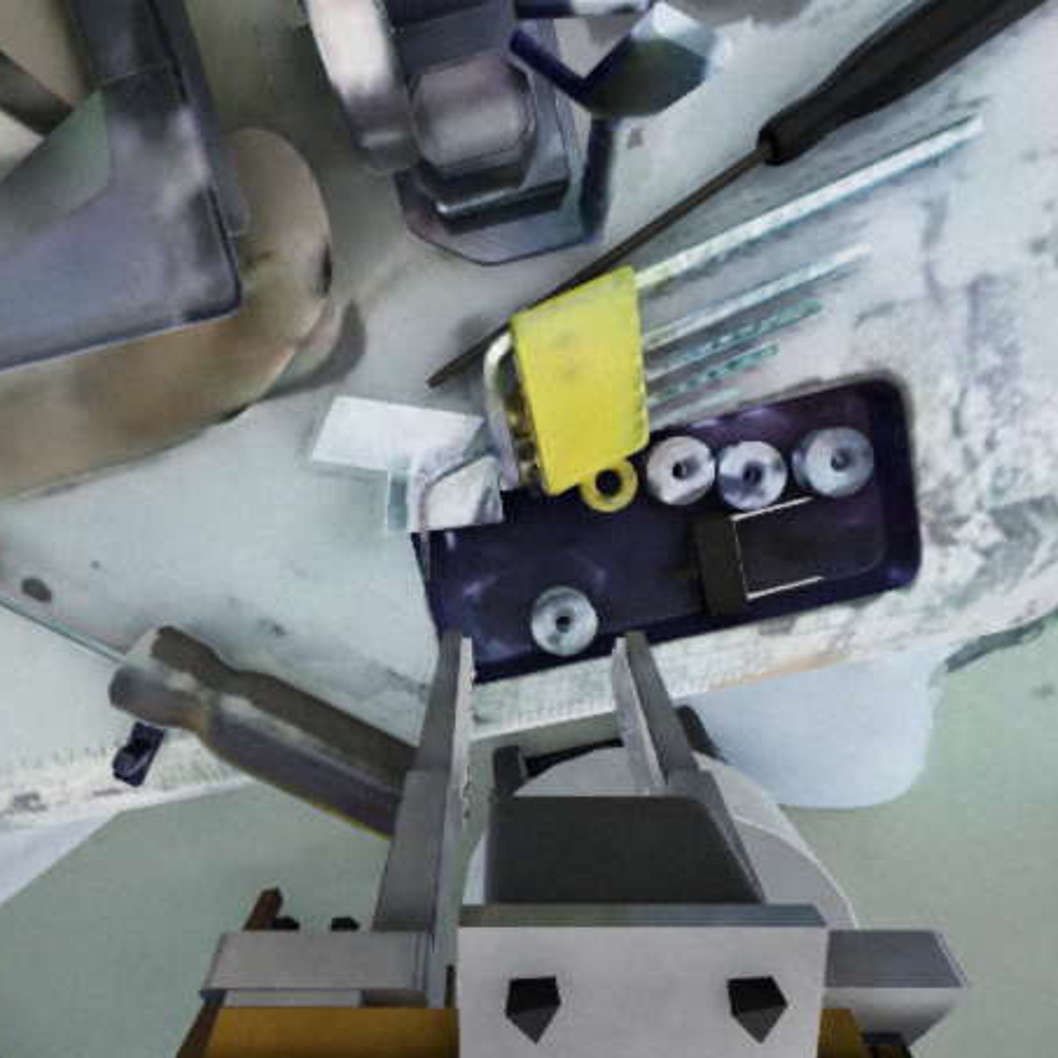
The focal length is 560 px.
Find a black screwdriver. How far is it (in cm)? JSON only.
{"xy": [933, 26], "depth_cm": 13.9}
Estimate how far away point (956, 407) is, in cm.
17.1
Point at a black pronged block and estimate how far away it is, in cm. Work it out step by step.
Pixel: (725, 596)
Opposite edges: (694, 518), (712, 616)
Span in the image = √((712 − 694)² + (616 − 518)²) = 100 px
True span ≈ 3.4 cm
Distance = focal length × true span / span in the image = 560 × 3.4 / 100 = 19.0 cm
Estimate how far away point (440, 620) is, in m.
0.19
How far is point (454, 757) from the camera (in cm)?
10.6
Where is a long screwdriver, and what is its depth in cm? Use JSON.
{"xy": [323, 746], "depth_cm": 16.1}
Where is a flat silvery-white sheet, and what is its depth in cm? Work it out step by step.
Pixel: (349, 430)
Opposite edges: (324, 421), (434, 476)
Span in the image = √((434 − 324)² + (476 − 421)²) = 123 px
True span ≈ 3.7 cm
Distance = focal length × true span / span in the image = 560 × 3.7 / 123 = 16.8 cm
